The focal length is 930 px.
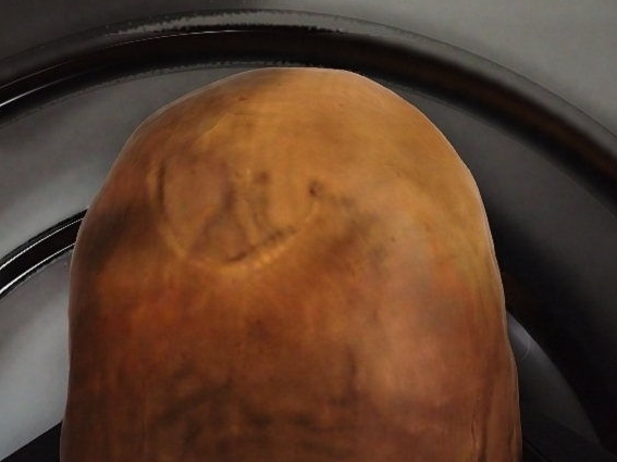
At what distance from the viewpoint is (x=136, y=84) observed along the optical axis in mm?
168

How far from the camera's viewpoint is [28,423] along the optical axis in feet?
0.504

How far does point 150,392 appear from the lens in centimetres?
9.4

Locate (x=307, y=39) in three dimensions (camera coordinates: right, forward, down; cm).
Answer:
(0.0, 16.9, -3.5)

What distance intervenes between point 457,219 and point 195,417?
1.38 inches

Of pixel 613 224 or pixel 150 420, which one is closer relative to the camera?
pixel 150 420

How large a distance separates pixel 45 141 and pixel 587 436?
0.107 meters

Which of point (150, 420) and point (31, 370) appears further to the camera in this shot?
point (31, 370)

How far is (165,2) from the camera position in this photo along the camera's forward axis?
0.160 meters

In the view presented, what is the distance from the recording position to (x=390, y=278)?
0.094m

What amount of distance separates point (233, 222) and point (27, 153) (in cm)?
8.3

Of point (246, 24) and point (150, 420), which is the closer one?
point (150, 420)

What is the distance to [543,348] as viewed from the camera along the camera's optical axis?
0.529 feet

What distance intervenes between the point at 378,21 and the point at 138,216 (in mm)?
79

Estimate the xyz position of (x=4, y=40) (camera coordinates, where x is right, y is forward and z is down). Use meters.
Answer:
(-0.051, 0.156, -0.032)

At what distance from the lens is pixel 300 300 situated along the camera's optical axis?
9.2 centimetres

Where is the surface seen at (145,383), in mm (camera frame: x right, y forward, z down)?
(-17, 95, 15)

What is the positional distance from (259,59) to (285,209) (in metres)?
0.081

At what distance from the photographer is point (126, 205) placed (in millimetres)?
102

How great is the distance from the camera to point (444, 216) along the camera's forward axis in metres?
0.100

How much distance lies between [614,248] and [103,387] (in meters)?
0.101
